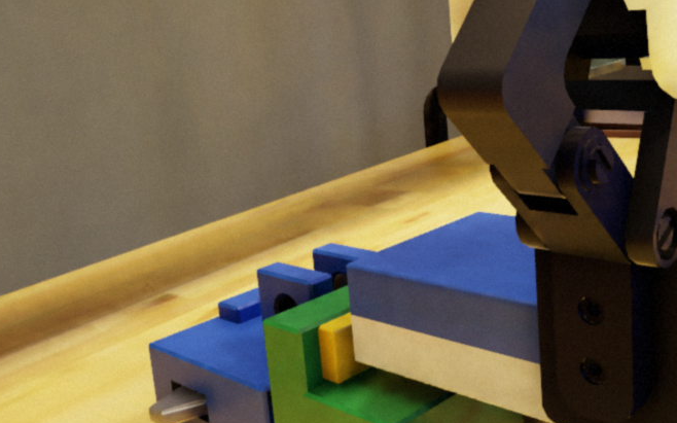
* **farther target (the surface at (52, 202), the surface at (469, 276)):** The surface at (52, 202).
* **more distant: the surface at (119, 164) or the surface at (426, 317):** The surface at (119, 164).
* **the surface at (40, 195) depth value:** 64 centimeters.
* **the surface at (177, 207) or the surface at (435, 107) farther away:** The surface at (435, 107).
